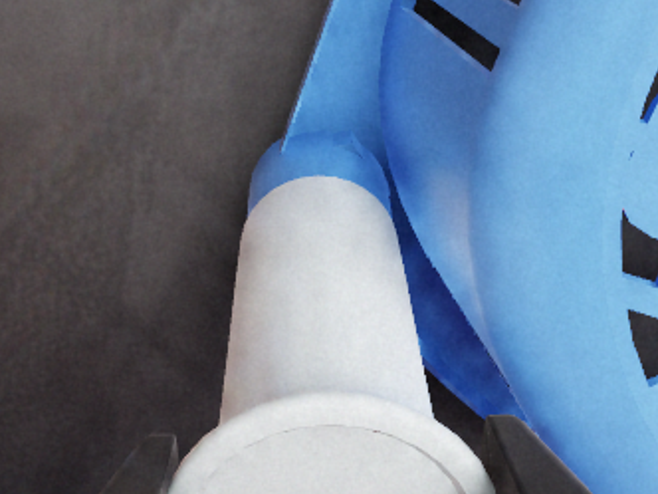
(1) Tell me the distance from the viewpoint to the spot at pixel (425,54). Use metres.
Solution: approximately 0.150 m
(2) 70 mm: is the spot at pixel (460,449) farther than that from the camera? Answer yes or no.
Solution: yes
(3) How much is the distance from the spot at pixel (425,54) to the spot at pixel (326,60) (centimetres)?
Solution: approximately 2.7 cm
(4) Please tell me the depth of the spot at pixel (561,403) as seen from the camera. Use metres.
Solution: approximately 0.133 m
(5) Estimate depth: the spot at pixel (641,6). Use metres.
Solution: approximately 0.114 m
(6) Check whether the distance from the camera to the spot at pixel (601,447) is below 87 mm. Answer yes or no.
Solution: no
